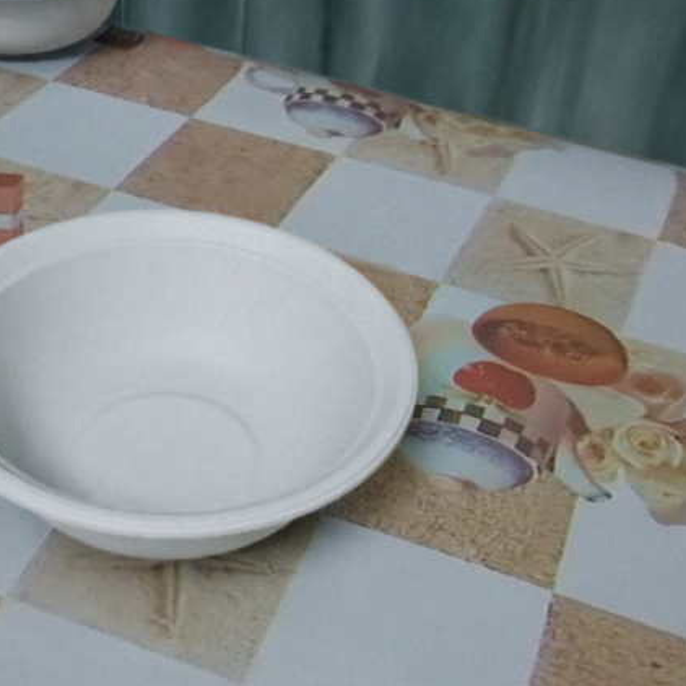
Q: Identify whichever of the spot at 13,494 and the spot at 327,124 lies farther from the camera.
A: the spot at 327,124
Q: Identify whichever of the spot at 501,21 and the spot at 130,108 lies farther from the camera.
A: the spot at 501,21
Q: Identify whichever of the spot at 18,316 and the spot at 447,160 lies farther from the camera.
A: the spot at 447,160
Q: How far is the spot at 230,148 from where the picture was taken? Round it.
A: 49 cm
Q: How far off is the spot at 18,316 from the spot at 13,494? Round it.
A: 9 cm
